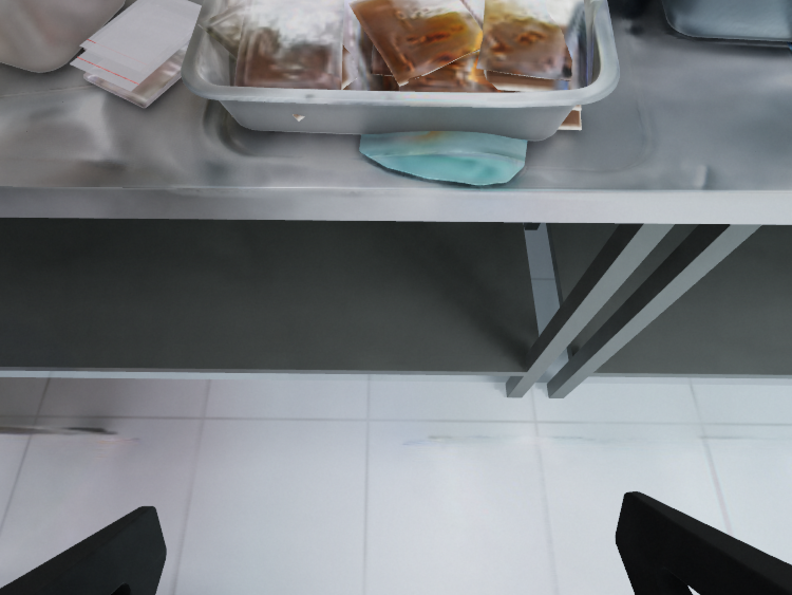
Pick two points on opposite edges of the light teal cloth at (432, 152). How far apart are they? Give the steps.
Physical size ≈ 13.1 cm
Endpoints: (360, 143), (524, 164)
Apparent size = sqrt((524 - 360)^2 + (164 - 143)^2) = 165 px
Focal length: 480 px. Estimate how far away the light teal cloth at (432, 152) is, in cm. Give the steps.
Distance = focal length * physical size / apparent size = 480 * 13.1 / 165 = 38.1 cm
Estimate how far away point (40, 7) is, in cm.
38.6
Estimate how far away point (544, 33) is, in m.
0.341
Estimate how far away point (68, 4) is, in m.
0.407
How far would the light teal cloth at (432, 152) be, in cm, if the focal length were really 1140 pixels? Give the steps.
Distance = focal length * physical size / apparent size = 1140 * 13.1 / 165 = 90.5 cm
